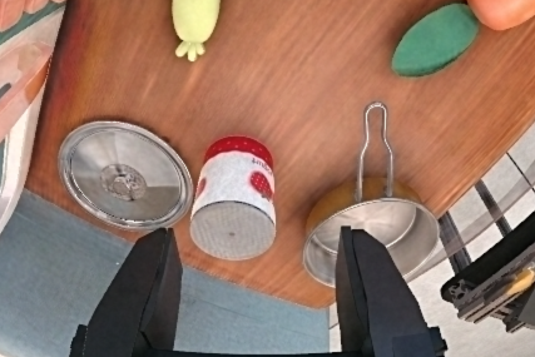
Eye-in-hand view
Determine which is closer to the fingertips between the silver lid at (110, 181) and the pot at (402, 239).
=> The silver lid is closer.
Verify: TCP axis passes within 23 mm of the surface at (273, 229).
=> no
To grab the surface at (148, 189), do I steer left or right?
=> For the surface at (148, 189), it's left.
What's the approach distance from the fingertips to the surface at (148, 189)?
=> 109 mm ahead.
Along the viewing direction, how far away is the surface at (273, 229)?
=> I'd say 188 mm.
